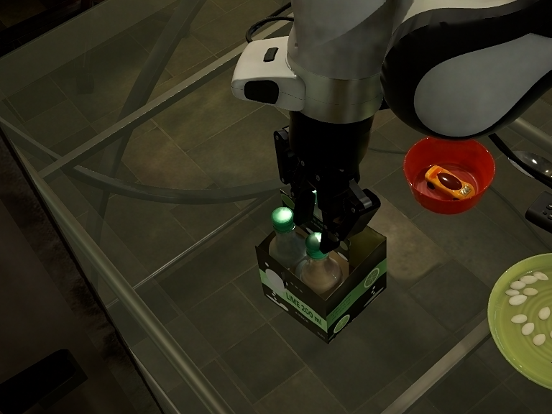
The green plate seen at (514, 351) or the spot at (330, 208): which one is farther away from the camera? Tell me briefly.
The green plate seen at (514, 351) sits farther back.

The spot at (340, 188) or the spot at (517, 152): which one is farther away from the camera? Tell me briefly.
The spot at (517, 152) sits farther back.

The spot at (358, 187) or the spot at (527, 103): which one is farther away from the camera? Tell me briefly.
The spot at (358, 187) sits farther back.

